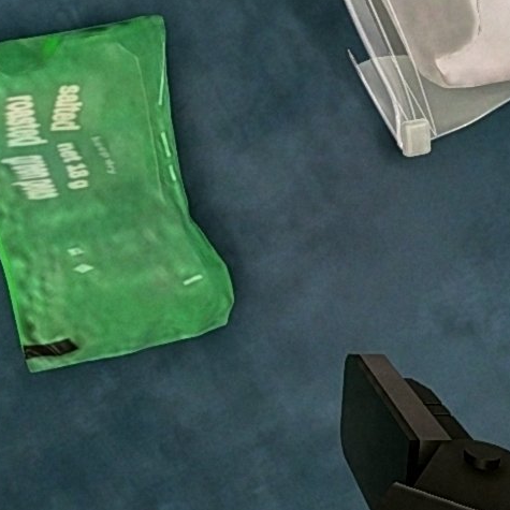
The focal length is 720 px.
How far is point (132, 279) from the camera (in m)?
0.209
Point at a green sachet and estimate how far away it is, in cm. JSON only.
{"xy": [69, 121], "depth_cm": 20.3}
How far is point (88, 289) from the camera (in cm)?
21.0
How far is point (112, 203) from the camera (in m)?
0.206
